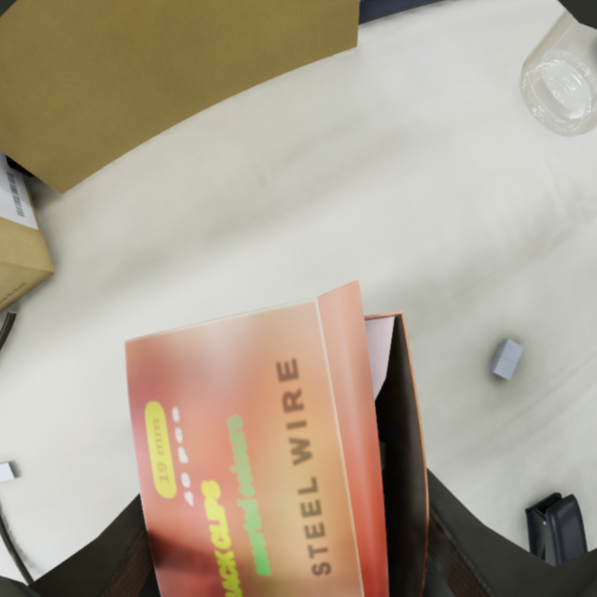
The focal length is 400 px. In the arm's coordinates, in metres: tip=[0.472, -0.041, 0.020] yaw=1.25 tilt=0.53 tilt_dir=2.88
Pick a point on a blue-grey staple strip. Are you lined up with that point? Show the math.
Blue-grey staple strip: pixel (508, 354)
Spot straight below the gripper: (290, 460)
Offset right in the picture ≈ 0.124 m
Offset up in the picture ≈ 0.016 m
Picture right, in the arm's axes = (cos(yaw), sin(yaw)) = (cos(1.25), sin(1.25)) = (0.315, 0.949)
Picture up, in the arm's axes = (-sin(yaw), cos(yaw)) = (-0.949, 0.315)
Move = offset right · picture right + offset up · picture up = 0.124 · (0.315, 0.949) + 0.016 · (-0.949, 0.315) = (0.024, 0.123) m
Target = tip + move = (0.472, -0.041) + (0.024, 0.123) = (0.496, 0.082) m
Length of the move = √(0.024² + 0.123²) = 0.125 m
Lined up (within 0.02 m)? 0.125 ≥ 0.02, so no
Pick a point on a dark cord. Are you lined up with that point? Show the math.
Dark cord: pixel (1, 335)
Spot straight below the gripper: (290, 460)
Offset right in the picture ≈ -0.189 m
Offset up in the picture ≈ 0.033 m
Picture right, in the arm's axes = (cos(yaw), sin(yaw)) = (cos(1.25), sin(1.25)) = (0.315, 0.949)
Picture up, in the arm's axes = (-sin(yaw), cos(yaw)) = (-0.949, 0.315)
Move = offset right · picture right + offset up · picture up = -0.189 · (0.315, 0.949) + 0.033 · (-0.949, 0.315) = (-0.091, -0.169) m
Target = tip + move = (0.472, -0.041) + (-0.091, -0.169) = (0.381, -0.210) m
Length of the move = √((-0.091)² + (-0.169)²) = 0.192 m
Lined up (within 0.02 m)? 0.192 ≥ 0.02, so no
